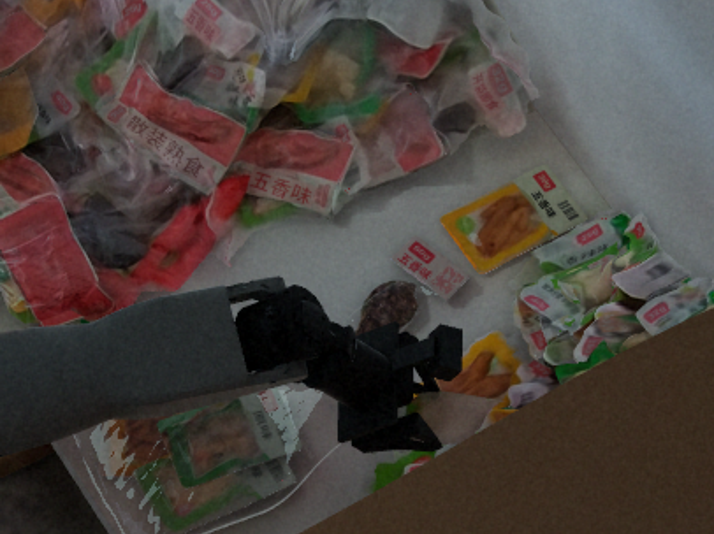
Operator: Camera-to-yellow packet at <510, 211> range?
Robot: About 3.67m.
